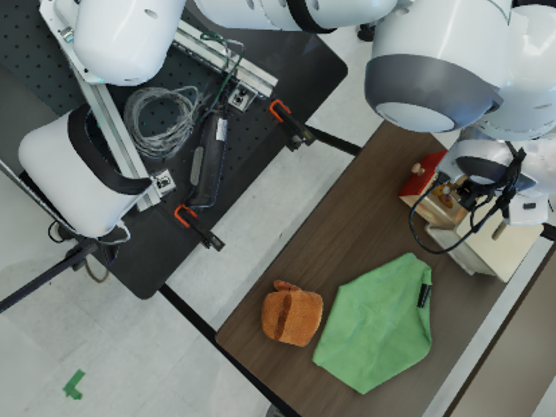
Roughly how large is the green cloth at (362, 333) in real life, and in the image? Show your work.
Real span ≈ 28.9 cm
Opposite edges: (314, 362), (431, 293)
Span in pixels = √((431 − 314)² + (362 − 293)²) = 136 px
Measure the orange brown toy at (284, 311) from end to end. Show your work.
Real span ≈ 11.4 cm
Opposite edges: (263, 305), (319, 323)
Span in pixels = √((319 − 263)² + (323 − 305)²) = 59 px
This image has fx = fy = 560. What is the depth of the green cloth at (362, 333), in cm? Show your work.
Distance = focal length × real span / span in pixels = 560 × 28.9 / 136 = 119.0 cm
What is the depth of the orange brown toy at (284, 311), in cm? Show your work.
Distance = focal length × real span / span in pixels = 560 × 11.4 / 59 = 108.2 cm
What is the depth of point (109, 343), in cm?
168.1
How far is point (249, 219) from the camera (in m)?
1.824
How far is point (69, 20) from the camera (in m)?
0.871
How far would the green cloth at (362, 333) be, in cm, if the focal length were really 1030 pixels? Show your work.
Distance = focal length × real span / span in pixels = 1030 × 28.9 / 136 = 218.9 cm
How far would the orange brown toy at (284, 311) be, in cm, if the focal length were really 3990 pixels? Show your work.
Distance = focal length × real span / span in pixels = 3990 × 11.4 / 59 = 770.9 cm
